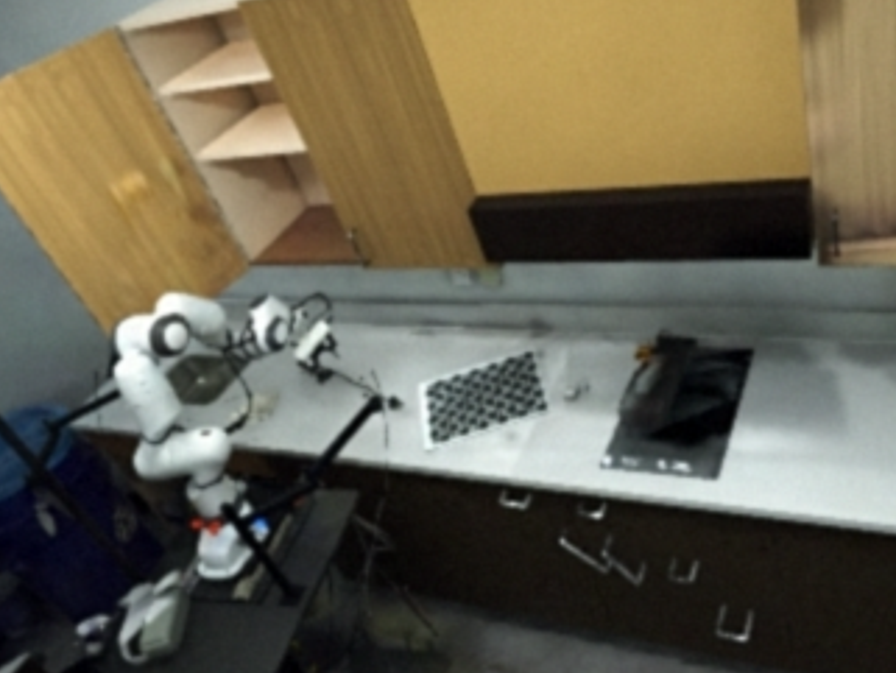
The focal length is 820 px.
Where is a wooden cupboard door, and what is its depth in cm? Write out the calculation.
Pixel: (90, 163)
Opposite edges: (28, 231), (178, 144)
Span in pixels = √((178 − 28)² + (231 − 144)²) = 173 px
Actual span ≈ 44.9 cm
Depth = focal length × actual span ÷ span in pixels = 820 × 44.9 ÷ 173 = 212.8 cm
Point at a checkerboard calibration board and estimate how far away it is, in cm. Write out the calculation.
Pixel: (506, 383)
Opposite edges: (421, 418), (540, 380)
Span in pixels = √((540 − 421)² + (418 − 380)²) = 125 px
Actual span ≈ 38.2 cm
Depth = focal length × actual span ÷ span in pixels = 820 × 38.2 ÷ 125 = 250.6 cm
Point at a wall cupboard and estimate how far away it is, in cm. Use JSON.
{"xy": [196, 71], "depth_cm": 225.8}
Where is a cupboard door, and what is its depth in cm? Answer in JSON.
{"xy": [400, 166], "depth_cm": 203.0}
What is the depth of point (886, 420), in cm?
203.6
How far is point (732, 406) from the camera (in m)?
2.210
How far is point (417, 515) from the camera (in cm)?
259.8
